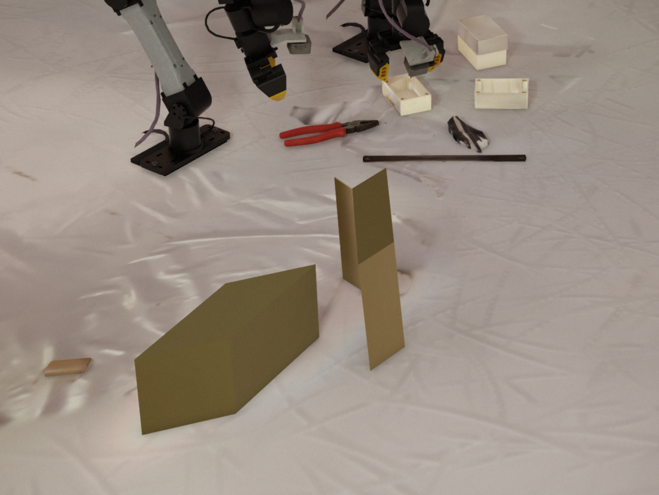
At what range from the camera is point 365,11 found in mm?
4956

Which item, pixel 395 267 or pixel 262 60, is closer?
pixel 395 267

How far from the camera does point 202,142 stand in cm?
462.3

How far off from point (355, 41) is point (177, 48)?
0.61 meters

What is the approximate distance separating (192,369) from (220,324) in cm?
9.3

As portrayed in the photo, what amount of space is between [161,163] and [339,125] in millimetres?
379

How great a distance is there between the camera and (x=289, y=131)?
4.67 meters

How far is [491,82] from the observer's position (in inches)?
188.74

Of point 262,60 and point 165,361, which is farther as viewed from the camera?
point 262,60

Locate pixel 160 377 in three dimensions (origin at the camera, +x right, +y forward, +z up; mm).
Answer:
(-276, 3765, -212)

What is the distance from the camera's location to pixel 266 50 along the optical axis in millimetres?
4414

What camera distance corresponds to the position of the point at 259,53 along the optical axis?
4410 mm

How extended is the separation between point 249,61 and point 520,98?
64.0 centimetres

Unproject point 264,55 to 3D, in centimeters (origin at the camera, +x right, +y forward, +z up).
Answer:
(-12.5, 440.6, 36.6)

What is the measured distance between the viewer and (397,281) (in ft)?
12.91

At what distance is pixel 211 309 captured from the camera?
3853 mm

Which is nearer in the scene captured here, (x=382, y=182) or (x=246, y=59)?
(x=382, y=182)
